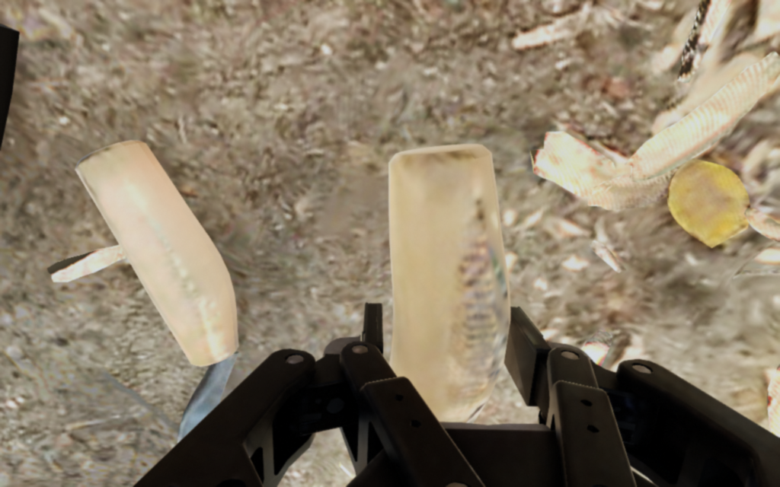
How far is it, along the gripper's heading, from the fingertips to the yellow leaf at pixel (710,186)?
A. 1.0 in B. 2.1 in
B
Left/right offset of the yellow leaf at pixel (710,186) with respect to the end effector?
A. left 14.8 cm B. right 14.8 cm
B
